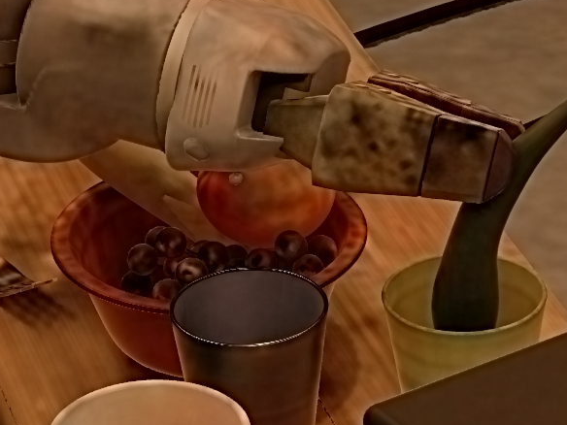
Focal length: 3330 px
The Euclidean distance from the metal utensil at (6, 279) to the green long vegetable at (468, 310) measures 33 cm.
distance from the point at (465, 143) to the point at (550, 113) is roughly 5 cm
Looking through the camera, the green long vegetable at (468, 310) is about 160 cm away.
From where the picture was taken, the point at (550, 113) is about 156 cm away.
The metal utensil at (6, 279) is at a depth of 182 cm.
